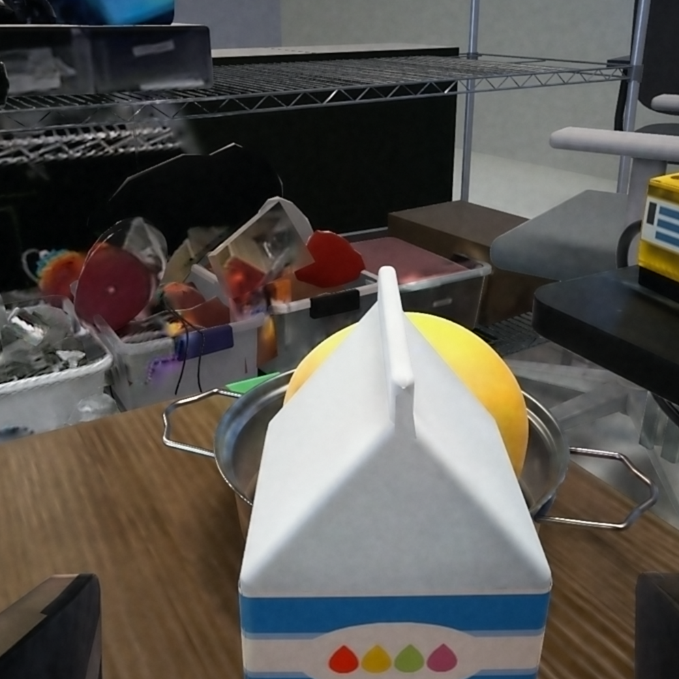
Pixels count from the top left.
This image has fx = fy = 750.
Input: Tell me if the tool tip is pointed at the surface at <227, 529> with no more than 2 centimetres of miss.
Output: Nope.
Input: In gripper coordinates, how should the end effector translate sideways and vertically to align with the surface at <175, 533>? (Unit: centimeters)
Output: Left: 5.6 centimetres and down: 1.6 centimetres.
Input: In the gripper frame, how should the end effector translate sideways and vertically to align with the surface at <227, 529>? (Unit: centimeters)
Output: Left: 4.1 centimetres and down: 1.5 centimetres.
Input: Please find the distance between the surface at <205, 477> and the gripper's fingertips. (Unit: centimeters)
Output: 15.4 centimetres.
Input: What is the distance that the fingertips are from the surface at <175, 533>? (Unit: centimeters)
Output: 13.2 centimetres.
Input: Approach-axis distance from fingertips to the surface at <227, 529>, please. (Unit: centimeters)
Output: 12.1 centimetres.
